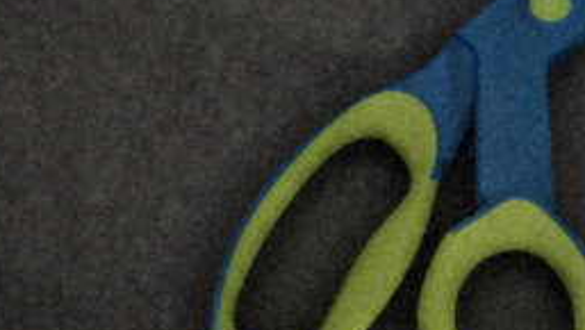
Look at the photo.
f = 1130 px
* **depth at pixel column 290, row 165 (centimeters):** 26.0
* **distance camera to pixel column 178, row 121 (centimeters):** 28.1
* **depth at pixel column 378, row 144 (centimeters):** 27.3
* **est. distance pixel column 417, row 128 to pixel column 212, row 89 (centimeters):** 5.4
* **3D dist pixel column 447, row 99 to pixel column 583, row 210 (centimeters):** 4.0
